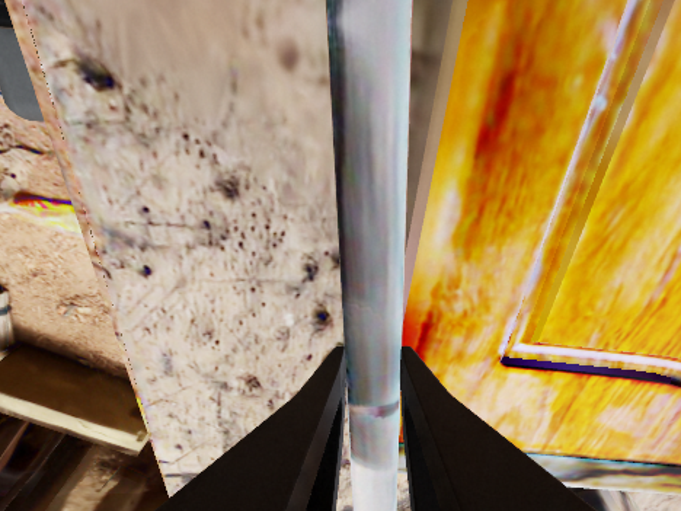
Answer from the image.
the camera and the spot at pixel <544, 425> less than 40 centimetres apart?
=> yes
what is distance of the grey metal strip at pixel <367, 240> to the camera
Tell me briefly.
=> Maybe 9.4 centimetres.
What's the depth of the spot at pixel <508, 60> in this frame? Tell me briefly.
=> Around 10.8 centimetres.
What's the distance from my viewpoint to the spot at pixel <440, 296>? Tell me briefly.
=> It's roughly 14.7 centimetres from the lens.
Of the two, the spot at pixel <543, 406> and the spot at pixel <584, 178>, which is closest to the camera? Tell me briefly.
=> The spot at pixel <584, 178> is closest.
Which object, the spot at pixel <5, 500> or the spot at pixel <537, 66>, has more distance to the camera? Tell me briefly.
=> The spot at pixel <5, 500>, it's more distant.
